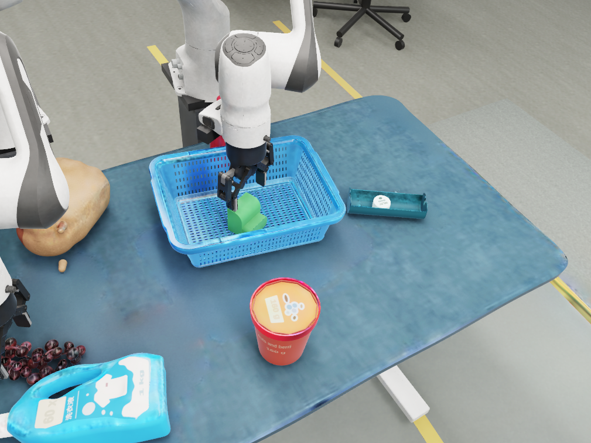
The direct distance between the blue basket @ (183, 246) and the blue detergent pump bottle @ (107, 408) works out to 0.30 m.
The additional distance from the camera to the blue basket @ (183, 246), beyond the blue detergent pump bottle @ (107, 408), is 0.18 m.
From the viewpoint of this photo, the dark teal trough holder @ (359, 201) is 1.24 m away.
